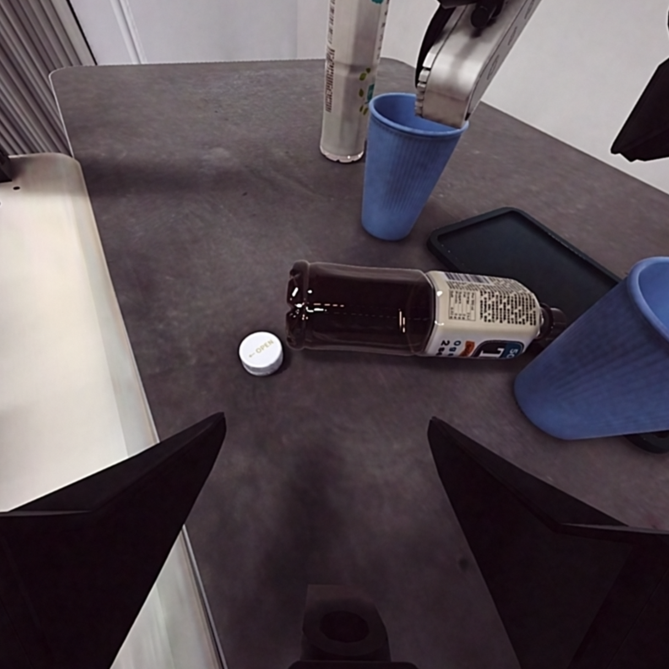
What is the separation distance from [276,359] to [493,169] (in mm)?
463

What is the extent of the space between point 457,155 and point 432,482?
48.8 cm

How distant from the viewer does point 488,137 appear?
0.498 metres

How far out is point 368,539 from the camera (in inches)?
6.04

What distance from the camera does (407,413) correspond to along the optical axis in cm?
19.6

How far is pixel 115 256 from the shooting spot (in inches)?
9.83

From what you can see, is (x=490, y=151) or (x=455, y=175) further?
(x=490, y=151)

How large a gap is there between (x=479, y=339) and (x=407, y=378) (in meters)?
0.058

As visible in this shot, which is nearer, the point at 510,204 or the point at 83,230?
the point at 83,230

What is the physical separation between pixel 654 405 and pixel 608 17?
66.6 cm

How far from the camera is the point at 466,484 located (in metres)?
0.088

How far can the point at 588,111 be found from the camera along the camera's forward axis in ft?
1.594

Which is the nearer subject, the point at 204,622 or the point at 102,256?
the point at 204,622

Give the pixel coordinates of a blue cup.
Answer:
(404, 183)

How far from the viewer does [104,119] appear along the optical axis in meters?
0.390

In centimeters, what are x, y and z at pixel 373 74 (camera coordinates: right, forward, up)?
(4.6, 32.3, 30.5)

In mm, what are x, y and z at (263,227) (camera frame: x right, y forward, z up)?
(-76, 294, 114)

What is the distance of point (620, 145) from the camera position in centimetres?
6.3
